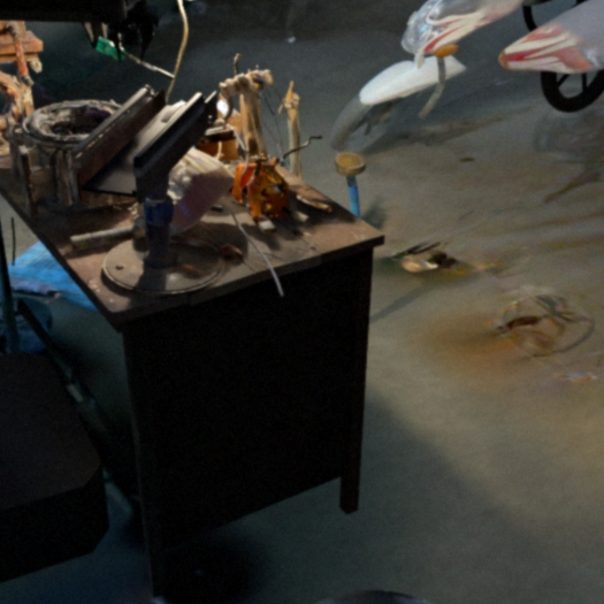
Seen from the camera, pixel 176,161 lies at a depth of 1.89 meters.
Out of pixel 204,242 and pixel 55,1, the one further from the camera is pixel 204,242.
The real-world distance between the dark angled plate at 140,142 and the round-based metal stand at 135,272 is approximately 0.26 meters.
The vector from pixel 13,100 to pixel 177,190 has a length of 0.62 meters.
